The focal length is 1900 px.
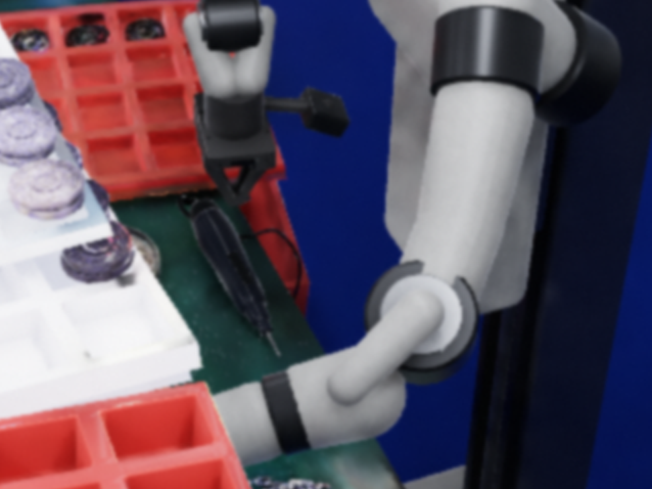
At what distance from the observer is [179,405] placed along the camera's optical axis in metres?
1.168

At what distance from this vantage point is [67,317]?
4.136 feet

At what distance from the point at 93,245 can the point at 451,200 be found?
0.318 m

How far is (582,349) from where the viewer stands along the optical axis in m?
2.067

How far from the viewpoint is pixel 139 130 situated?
2.188 m

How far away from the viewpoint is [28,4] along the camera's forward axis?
240.7cm

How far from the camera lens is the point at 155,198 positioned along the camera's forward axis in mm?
2135

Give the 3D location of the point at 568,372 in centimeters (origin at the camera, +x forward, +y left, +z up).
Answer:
(208.4, -26.4, -13.9)

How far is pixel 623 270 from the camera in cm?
200.7

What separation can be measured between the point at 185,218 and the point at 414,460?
0.868 metres

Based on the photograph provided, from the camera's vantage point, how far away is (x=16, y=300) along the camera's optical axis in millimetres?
1302

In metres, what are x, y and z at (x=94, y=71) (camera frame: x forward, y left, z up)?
(2.301, 0.281, 0.211)

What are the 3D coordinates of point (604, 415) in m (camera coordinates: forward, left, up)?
(2.929, -0.424, -0.262)

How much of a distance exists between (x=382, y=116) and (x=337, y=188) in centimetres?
22.1

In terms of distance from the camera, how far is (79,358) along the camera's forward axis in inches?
48.50
